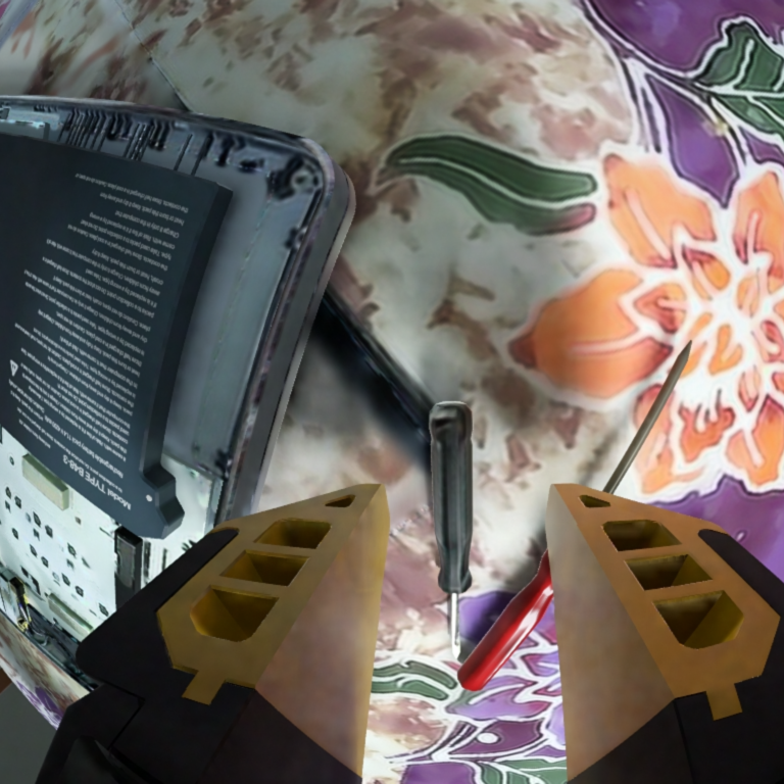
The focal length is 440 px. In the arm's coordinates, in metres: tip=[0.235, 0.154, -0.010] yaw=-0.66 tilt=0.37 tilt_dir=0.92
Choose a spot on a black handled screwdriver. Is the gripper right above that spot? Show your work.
Black handled screwdriver: pixel (455, 429)
Where the gripper would land: (465, 491)
Error right in the picture ≈ -0.002 m
Error up in the picture ≈ 0.016 m
Picture right, in the arm's axes = (cos(yaw), sin(yaw)) = (cos(-0.66), sin(-0.66)) = (0.790, -0.613)
Picture up, in the arm's axes = (-sin(yaw), cos(yaw)) = (0.613, 0.790)
Move = error right × picture right + error up × picture up = -0.002 × (0.790, -0.613) + 0.016 × (0.613, 0.790) = (0.008, 0.014) m
Goal = tip + move = (0.235, 0.154) + (0.008, 0.014) = (0.243, 0.168) m
Length of the move = √(0.008² + 0.014²) = 0.016 m
Lined up (within 0.02 m)? 0.016 < 0.02, so yes
